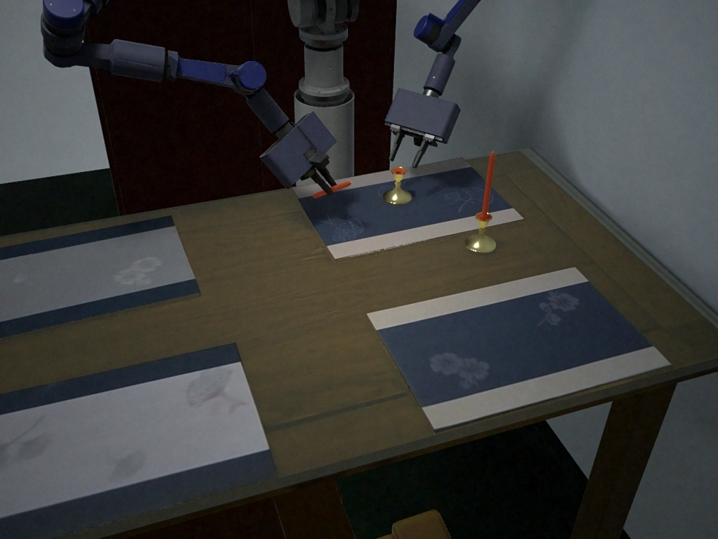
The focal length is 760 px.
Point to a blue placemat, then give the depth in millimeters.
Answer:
(510, 347), 1347 millimeters

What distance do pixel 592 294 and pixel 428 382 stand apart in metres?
0.416

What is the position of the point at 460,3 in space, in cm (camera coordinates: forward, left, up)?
(164.4, -22.0, 57.6)

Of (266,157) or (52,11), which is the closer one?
(52,11)

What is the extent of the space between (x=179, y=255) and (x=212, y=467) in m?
0.556

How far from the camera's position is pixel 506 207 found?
172.4 cm

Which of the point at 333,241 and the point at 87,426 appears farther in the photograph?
the point at 333,241

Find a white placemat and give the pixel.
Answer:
(111, 422)

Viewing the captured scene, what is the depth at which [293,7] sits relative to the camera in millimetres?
1876

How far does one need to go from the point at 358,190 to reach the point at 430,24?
1.318 feet

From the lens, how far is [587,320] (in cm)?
141.1

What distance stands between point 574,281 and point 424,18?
0.671 meters

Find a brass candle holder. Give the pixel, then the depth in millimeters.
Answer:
(397,194), 1732 millimeters

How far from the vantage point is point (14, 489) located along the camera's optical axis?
1.091 metres

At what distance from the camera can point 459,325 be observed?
1.394 meters

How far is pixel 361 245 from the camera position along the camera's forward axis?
1.593m

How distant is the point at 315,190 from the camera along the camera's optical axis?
1771 millimetres

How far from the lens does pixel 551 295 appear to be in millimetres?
1468

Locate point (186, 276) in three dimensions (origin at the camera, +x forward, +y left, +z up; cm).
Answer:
(149.9, 34.1, -1.5)

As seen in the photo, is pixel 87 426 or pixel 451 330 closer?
pixel 87 426
